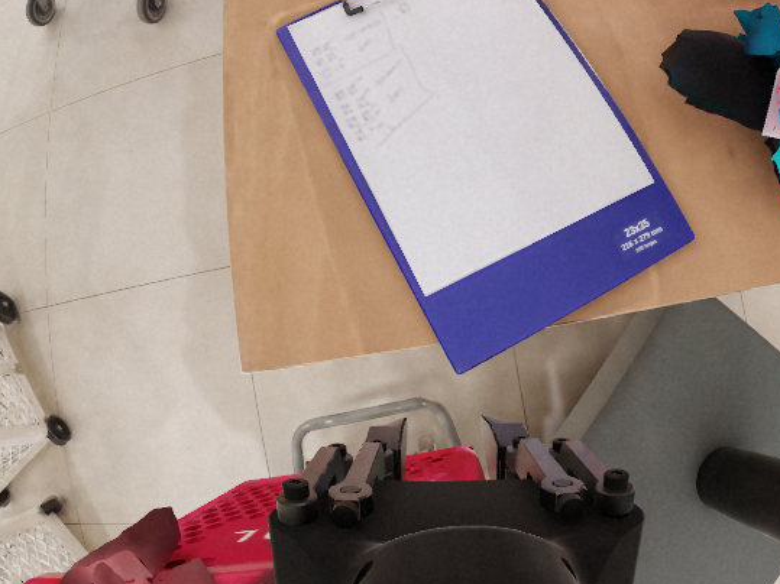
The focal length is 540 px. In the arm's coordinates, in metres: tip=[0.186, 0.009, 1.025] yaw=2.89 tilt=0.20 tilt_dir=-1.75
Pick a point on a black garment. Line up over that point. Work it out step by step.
Black garment: pixel (750, 81)
Going straight down, the gripper lands at: (437, 376)
Error right in the image ≈ 0.267 m
Error up in the image ≈ 0.247 m
Image right, in the arm's axes = (cos(yaw), sin(yaw)) = (cos(2.89), sin(2.89)) = (-0.969, 0.249)
Image up, in the arm's axes = (-sin(yaw), cos(yaw)) = (-0.249, -0.969)
Move = error right * image right + error up * image up = 0.267 * (-0.969, 0.249) + 0.247 * (-0.249, -0.969) = (-0.320, -0.173) m
Target = tip + move = (0.186, 0.009) + (-0.320, -0.173) = (-0.134, -0.164) m
Distance to move = sqrt((-0.320)^2 + (-0.173)^2) = 0.364 m
Lined up to begin with (within 0.02 m)? 0.364 >= 0.02, so no
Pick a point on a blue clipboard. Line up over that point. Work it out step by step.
Blue clipboard: pixel (417, 97)
Going straight down, the gripper lands at: (437, 376)
Error right in the image ≈ -0.013 m
Error up in the image ≈ 0.248 m
Image right, in the arm's axes = (cos(yaw), sin(yaw)) = (cos(2.89), sin(2.89)) = (-0.969, 0.249)
Image up, in the arm's axes = (-sin(yaw), cos(yaw)) = (-0.249, -0.969)
Move = error right * image right + error up * image up = -0.013 * (-0.969, 0.249) + 0.248 * (-0.249, -0.969) = (-0.049, -0.244) m
Target = tip + move = (0.186, 0.009) + (-0.049, -0.244) = (0.137, -0.235) m
Distance to move = sqrt((-0.049)^2 + (-0.244)^2) = 0.249 m
Lined up to begin with (within 0.02 m)? 0.249 >= 0.02, so no
